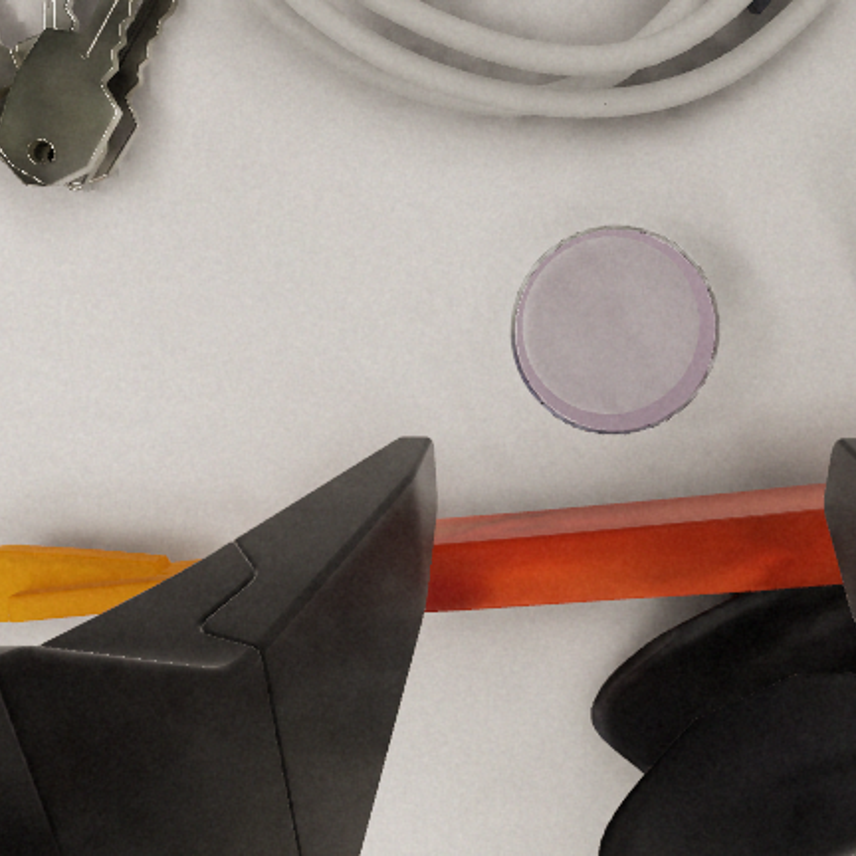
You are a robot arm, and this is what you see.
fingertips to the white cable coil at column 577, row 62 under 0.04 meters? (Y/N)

N

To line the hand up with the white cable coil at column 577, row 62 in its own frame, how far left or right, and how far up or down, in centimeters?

Left 0.6 centimeters; up 4.4 centimeters

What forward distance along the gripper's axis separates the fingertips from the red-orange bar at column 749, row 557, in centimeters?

2.7 centimeters

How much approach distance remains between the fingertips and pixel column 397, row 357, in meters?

0.057 meters

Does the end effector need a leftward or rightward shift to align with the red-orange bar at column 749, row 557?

Right

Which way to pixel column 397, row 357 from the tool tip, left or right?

Left

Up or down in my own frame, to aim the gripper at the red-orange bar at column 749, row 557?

Down

